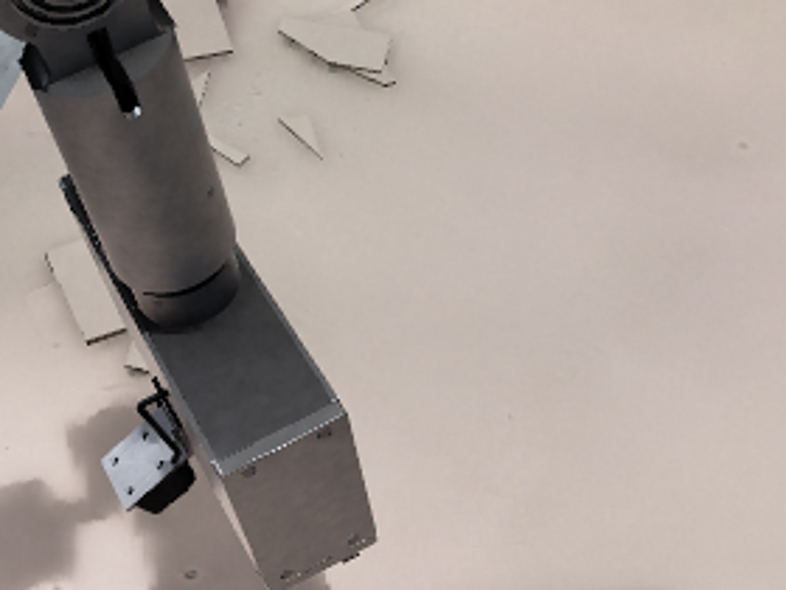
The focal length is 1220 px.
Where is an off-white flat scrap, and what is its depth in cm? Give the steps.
Location: (349, 49)
Opposite edges: (286, 37), (387, 54)
Apparent span = sqrt((387 - 286)**2 + (54 - 37)**2) = 102 px
Actual span ~ 6.7 cm
Depth = focal length * actual span / apparent span = 1220 * 6.7 / 102 = 80.1 cm
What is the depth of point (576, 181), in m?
0.741
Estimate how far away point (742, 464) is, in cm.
62.9
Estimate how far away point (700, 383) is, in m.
0.658
